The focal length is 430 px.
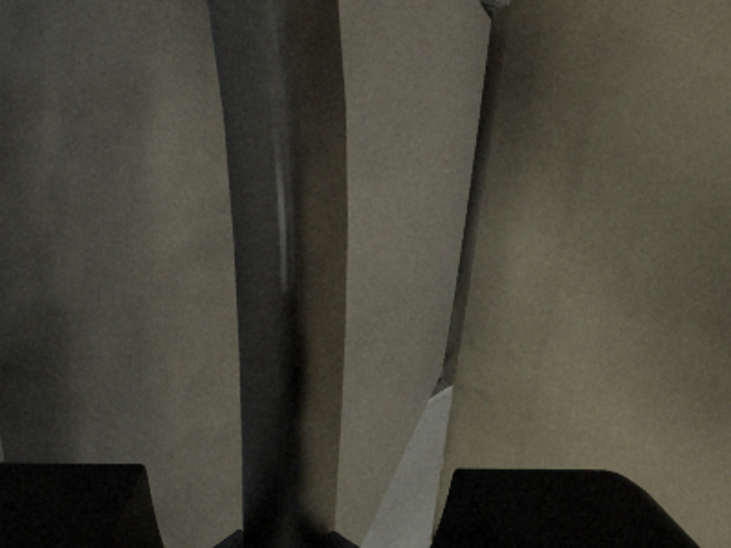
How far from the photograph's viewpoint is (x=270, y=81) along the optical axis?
0.08 metres

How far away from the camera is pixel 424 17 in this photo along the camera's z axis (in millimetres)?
338

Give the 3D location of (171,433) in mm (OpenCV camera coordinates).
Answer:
(-75, 56, 156)

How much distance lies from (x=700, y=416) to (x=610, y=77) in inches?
18.70

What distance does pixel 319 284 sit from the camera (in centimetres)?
10.5

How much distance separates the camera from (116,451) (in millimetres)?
133

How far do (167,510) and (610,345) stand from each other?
2.387ft

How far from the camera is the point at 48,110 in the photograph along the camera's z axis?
8.5 cm

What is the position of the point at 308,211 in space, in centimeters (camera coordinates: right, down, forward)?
(-1.5, -1.6, 9.4)

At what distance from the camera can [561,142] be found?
0.72 m

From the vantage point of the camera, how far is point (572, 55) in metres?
0.68

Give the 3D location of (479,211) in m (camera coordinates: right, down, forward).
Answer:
(0.185, -0.132, 0.836)

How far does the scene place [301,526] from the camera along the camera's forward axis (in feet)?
0.41

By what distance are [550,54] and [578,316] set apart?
41.3 cm

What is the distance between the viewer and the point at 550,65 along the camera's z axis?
2.305 feet
